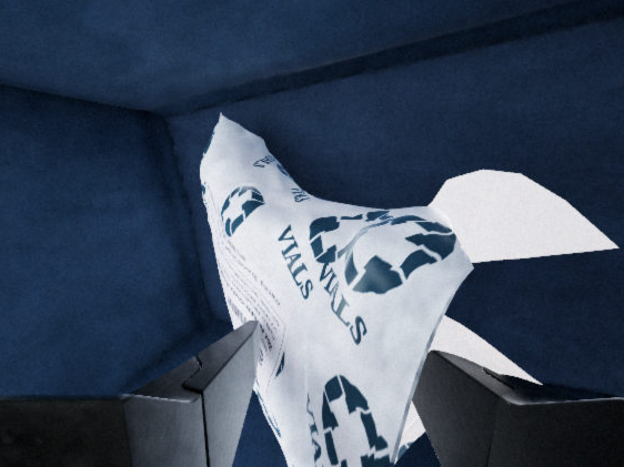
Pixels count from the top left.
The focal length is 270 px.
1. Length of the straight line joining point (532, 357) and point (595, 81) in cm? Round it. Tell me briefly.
It comes to 15 cm.
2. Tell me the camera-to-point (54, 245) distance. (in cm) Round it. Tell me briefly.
17 cm or so.
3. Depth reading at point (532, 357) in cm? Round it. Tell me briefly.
The depth is 17 cm.
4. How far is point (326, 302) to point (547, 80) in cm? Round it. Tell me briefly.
That's roughly 15 cm.
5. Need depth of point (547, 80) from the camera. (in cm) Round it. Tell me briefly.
Around 14 cm.
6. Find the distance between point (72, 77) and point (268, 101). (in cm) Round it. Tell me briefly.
Best guess: 11 cm.
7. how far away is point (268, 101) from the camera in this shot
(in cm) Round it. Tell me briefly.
Its depth is about 19 cm.
